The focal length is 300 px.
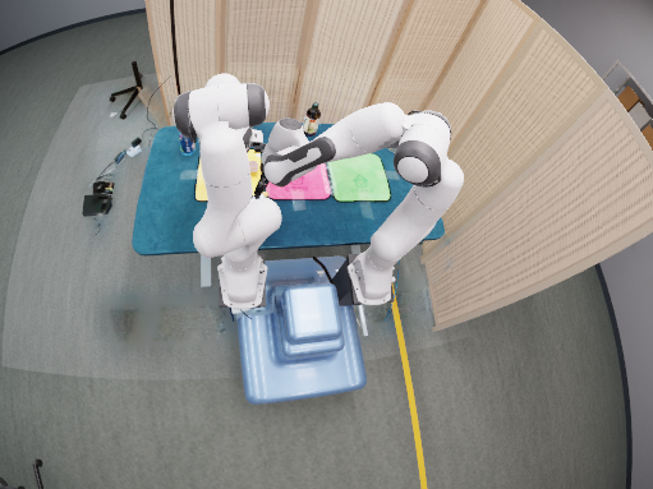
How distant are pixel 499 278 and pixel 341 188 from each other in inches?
36.12

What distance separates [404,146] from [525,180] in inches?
38.50

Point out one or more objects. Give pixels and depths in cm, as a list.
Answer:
- dark brown bottle (308,130): 142.1 cm
- black box (90,202): 175.7 cm

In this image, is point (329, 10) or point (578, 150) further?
point (329, 10)

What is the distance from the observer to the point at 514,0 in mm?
1006

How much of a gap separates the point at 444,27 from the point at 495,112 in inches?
25.90

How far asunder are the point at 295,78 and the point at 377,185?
860mm

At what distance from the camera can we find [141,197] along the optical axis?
1.139 meters

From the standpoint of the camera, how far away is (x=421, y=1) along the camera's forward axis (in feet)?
4.197

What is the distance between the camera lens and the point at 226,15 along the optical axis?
1301 mm

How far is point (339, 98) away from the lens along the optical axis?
1.894 meters

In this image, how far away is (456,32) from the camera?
4.783 feet

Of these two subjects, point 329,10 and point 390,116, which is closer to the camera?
point 390,116

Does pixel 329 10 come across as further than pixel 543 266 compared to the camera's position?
Yes

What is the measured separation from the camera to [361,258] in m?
1.121

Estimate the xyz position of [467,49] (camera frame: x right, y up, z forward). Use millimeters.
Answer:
(889, 1234, 1491)

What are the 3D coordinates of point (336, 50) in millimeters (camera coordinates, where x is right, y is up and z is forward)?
(60, 1127, 1509)

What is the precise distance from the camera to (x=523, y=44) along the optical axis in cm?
104.8
